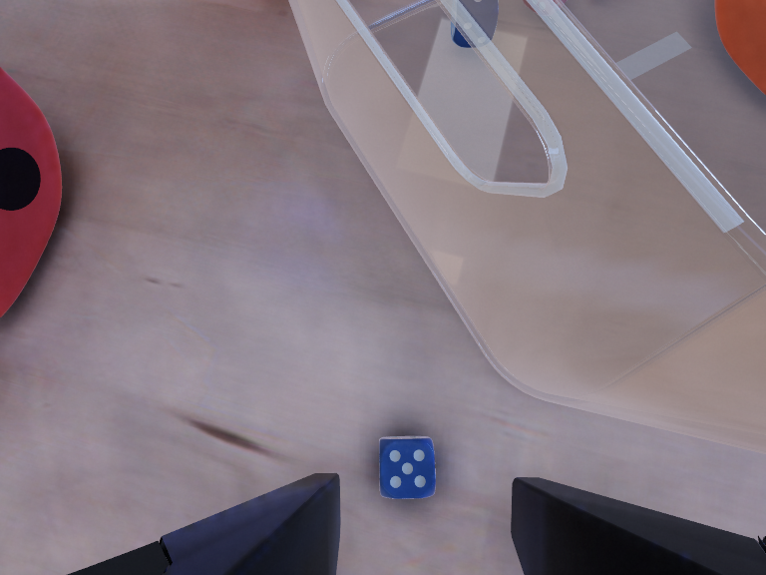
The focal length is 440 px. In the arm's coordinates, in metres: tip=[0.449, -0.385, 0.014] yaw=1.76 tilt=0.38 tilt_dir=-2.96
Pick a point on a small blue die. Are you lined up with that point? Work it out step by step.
Small blue die: at (415, 458)
Where the gripper would land: (410, 468)
Offset right in the image ≈ 0.002 m
Offset up in the image ≈ 0.003 m
Image right, in the arm's axes = (cos(yaw), sin(yaw)) = (cos(1.76), sin(1.76)) = (-0.188, 0.982)
Image up, in the arm's axes = (-sin(yaw), cos(yaw)) = (-0.982, -0.188)
Move = offset right × image right + offset up × image up = 0.002 × (-0.188, 0.982) + 0.003 × (-0.982, -0.188) = (-0.003, 0.001) m
New position = tip + move = (0.449, -0.385) + (-0.003, 0.001) = (0.446, -0.384) m
Length of the move = √((-0.003)² + 0.001²) = 0.003 m
Lined up (within 0.02 m)? 0.003 < 0.02, so yes
